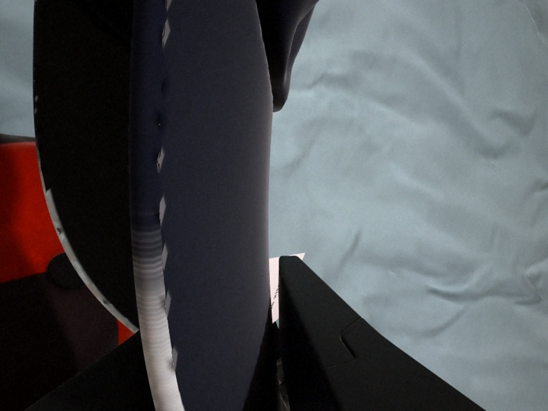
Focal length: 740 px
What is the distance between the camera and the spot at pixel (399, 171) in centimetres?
64.4cm
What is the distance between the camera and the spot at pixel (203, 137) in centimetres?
8.6cm
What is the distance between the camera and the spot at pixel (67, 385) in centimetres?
9.7cm
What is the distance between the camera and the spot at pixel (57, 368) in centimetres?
23.3cm
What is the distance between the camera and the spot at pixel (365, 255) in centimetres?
59.9cm
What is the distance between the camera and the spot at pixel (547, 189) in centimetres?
82.9cm
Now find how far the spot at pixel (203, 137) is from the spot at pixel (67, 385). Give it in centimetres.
3.9cm
